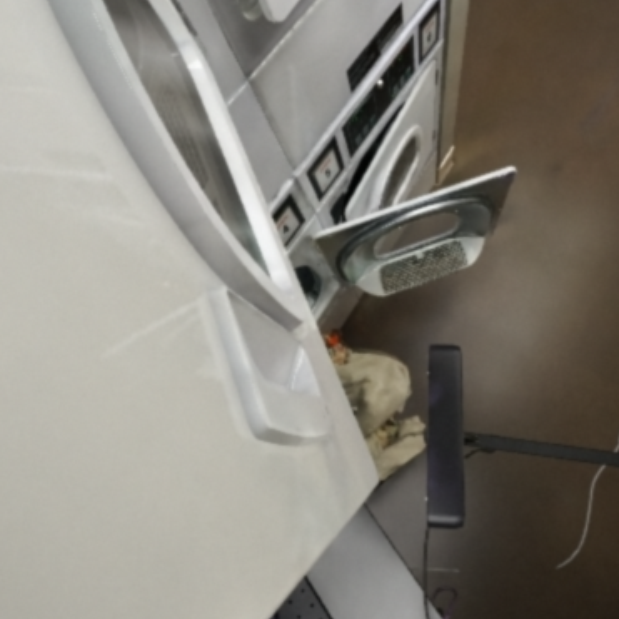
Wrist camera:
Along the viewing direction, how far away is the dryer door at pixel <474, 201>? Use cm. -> Around 114.7 cm
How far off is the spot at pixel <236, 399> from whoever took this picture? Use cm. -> Around 17.1 cm
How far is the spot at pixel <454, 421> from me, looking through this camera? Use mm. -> Around 424 mm
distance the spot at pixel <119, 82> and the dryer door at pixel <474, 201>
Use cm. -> Around 113.9 cm
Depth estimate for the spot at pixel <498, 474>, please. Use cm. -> Around 168.4 cm
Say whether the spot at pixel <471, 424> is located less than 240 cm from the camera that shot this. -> Yes
